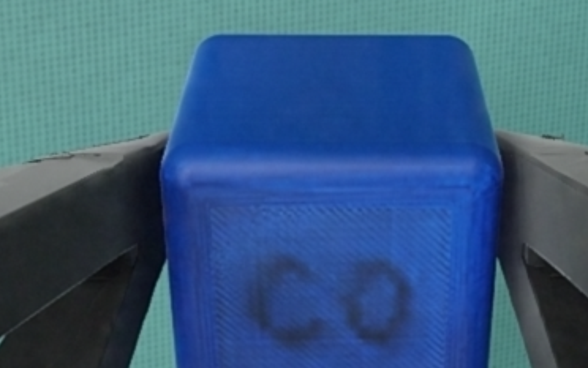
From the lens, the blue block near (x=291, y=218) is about 0.13 m away.
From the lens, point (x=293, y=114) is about 0.14 m away.
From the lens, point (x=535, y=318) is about 0.13 m away.
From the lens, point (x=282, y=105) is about 0.14 m away.
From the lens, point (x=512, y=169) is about 0.14 m away.
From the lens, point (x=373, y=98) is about 0.14 m away.
